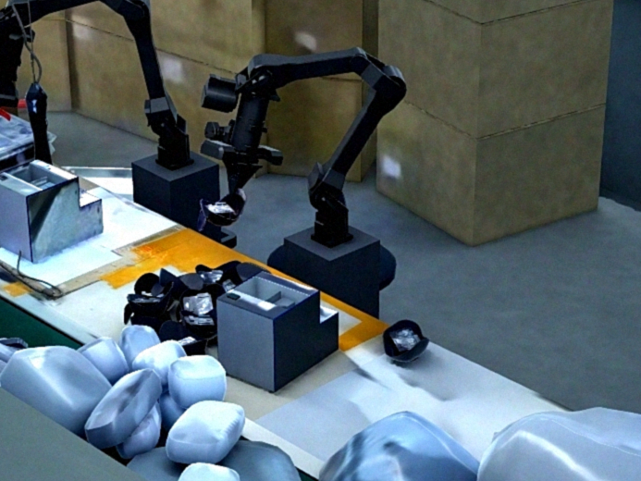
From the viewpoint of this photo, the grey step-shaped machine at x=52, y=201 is 3.46 m away.
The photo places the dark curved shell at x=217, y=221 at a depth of 3.40 m.
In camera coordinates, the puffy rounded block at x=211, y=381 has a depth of 2.85 m.
